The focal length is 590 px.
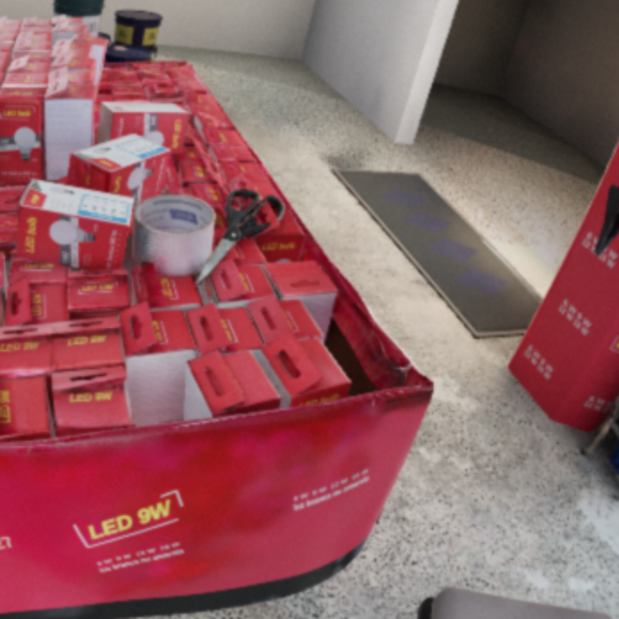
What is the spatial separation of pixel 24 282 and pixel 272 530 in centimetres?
31.1

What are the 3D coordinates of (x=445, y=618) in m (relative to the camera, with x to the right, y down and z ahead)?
(0.282, 0.658, 1.113)

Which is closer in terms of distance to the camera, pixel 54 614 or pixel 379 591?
pixel 54 614

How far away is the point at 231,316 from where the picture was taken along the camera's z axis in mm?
525

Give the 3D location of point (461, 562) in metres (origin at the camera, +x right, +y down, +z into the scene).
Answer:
(0.401, 0.682, 1.447)

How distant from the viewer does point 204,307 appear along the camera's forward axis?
1.705 ft

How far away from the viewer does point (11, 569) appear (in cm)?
41.2

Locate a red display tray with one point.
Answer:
(15, 541)

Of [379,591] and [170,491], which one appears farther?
[379,591]

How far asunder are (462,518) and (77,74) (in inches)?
57.67

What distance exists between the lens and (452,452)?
5.829 ft

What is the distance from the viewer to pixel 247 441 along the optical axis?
43.8 cm

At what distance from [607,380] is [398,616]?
3.610 feet

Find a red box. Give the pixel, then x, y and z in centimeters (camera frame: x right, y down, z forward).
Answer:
(86, 398), at (-16.5, 6.7, 41.4)

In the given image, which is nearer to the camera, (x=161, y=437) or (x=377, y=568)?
(x=161, y=437)

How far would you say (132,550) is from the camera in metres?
0.444

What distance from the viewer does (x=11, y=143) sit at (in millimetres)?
608

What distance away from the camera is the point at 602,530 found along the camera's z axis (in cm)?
161.3

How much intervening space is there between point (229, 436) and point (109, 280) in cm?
20.2
